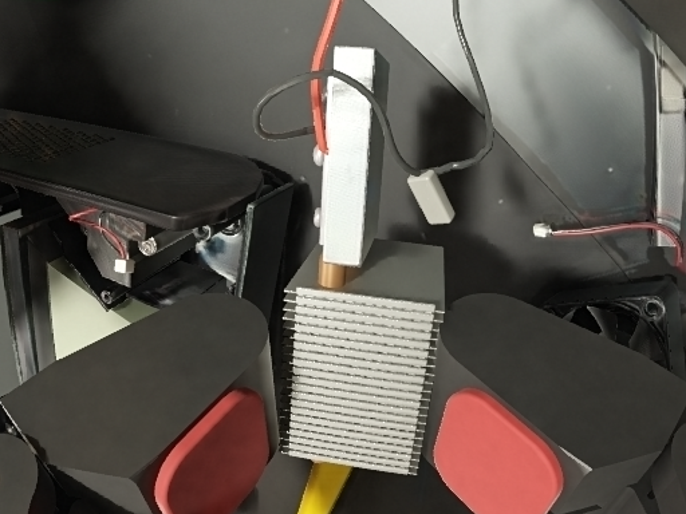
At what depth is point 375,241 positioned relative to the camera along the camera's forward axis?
15.2 cm

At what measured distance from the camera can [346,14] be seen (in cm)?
18.4

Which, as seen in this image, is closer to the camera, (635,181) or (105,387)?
(105,387)

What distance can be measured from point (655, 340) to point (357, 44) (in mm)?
141

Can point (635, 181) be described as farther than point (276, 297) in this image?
No

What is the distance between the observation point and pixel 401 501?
24.9cm

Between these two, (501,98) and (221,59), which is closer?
(501,98)

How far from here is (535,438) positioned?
9.2 cm

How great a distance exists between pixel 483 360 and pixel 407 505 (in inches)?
6.88

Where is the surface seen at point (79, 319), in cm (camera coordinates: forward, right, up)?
(19.1, -9.8, -2.3)

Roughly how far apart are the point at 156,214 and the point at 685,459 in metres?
0.139

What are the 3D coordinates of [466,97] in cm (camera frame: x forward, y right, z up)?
(18.4, 4.3, 5.5)

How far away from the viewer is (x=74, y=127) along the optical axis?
0.217m

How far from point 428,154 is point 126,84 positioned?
0.130 m

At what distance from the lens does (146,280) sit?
211mm

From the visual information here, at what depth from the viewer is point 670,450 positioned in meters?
0.085

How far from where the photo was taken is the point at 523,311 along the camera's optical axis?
0.117 m

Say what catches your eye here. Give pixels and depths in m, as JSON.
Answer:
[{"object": "finned metal block", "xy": [343, 291], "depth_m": 0.117}]
